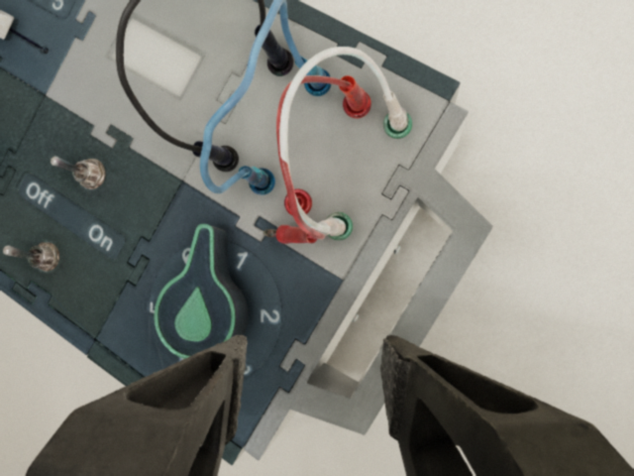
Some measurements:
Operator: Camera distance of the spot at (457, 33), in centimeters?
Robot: 31.3 cm
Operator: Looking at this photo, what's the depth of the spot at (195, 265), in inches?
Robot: 9.2 in
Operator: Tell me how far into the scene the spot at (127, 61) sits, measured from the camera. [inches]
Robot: 10.5 in
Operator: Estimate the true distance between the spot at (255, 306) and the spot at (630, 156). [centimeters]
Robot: 23.9 cm
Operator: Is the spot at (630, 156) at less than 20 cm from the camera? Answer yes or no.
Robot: no
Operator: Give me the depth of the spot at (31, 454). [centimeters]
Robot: 37.2 cm
